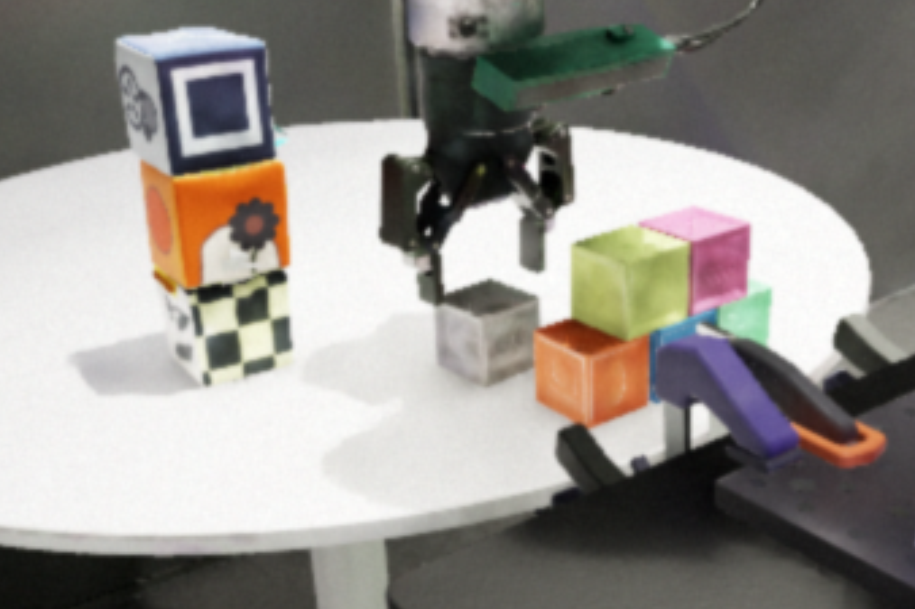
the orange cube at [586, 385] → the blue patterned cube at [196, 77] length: 31.4 cm
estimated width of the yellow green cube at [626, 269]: 7.3 cm
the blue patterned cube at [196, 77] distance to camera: 73.6 cm
